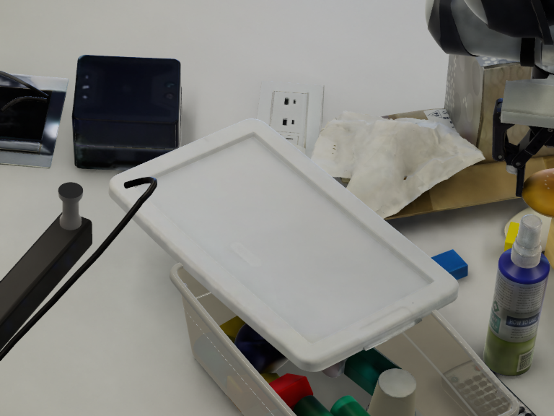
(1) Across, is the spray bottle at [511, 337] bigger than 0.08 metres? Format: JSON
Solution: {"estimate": false}
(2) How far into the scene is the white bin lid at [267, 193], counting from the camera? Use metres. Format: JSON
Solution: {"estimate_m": 2.3}
